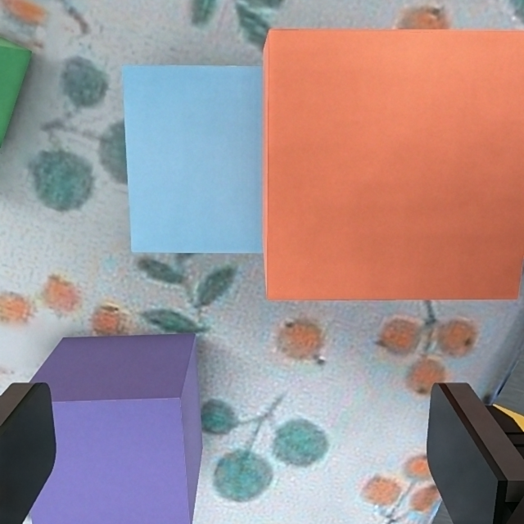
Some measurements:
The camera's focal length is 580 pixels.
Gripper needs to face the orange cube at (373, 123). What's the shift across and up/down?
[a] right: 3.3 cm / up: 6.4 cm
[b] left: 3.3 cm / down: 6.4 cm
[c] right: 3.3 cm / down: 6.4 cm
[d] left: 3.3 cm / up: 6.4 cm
[a] right: 3.3 cm / up: 6.4 cm
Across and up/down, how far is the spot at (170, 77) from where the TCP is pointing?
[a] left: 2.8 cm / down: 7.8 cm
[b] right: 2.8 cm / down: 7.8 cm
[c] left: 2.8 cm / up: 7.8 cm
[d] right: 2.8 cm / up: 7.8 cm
[c] left: 2.8 cm / up: 7.8 cm
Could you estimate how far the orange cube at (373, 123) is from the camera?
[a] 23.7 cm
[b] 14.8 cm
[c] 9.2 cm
[b] 14.8 cm
